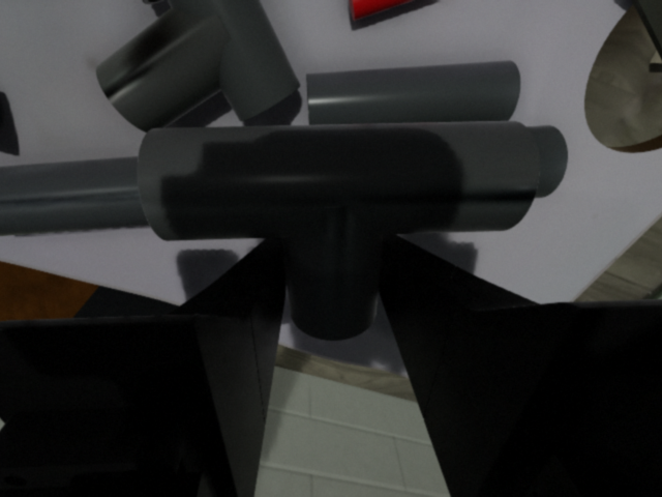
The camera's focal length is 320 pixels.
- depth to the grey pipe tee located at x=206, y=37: 11.7 centimetres
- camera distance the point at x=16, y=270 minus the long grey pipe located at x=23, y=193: 24.9 centimetres
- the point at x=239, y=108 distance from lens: 13.6 centimetres
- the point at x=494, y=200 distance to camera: 8.0 centimetres
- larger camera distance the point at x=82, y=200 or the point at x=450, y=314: the point at x=82, y=200
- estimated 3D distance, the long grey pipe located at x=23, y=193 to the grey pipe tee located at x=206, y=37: 11.3 centimetres
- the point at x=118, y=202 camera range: 14.6 centimetres
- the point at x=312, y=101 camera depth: 13.7 centimetres
